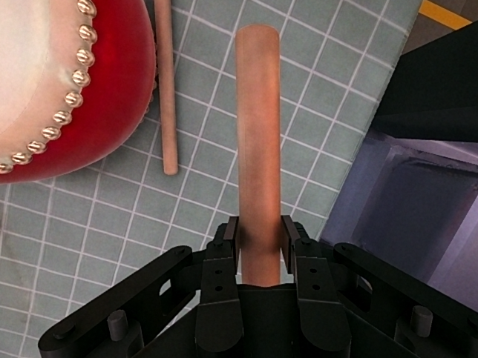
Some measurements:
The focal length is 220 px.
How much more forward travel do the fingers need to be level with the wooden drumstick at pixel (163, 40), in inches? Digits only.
4.6
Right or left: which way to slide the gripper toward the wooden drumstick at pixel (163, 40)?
left
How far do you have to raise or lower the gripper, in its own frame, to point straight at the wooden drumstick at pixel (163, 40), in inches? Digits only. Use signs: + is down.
-6.2
